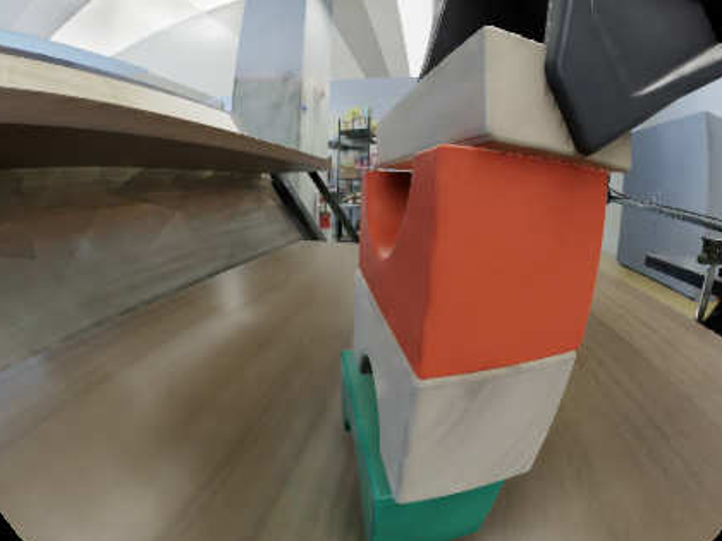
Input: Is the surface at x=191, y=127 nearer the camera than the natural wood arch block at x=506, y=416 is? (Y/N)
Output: N
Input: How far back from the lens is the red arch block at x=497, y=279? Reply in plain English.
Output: Looking through the camera, the red arch block at x=497, y=279 is about 3.6 centimetres away.
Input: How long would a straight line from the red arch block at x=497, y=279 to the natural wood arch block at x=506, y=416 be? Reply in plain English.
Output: The Euclidean distance from the red arch block at x=497, y=279 to the natural wood arch block at x=506, y=416 measures 2.4 centimetres.
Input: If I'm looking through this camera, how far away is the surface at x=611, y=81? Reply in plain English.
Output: The z-distance from the camera to the surface at x=611, y=81 is 2.5 centimetres.
